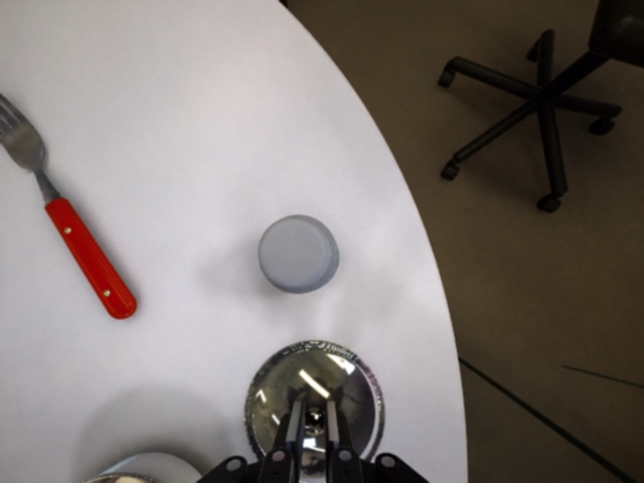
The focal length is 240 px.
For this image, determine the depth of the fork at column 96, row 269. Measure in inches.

6.2 in.

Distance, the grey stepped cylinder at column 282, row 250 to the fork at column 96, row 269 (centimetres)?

14.5 cm.

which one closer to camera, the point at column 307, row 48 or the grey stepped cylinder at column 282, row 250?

The grey stepped cylinder at column 282, row 250.

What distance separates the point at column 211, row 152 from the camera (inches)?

6.9 in.

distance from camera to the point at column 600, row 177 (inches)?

35.8 in.

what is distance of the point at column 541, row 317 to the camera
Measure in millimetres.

859 mm.

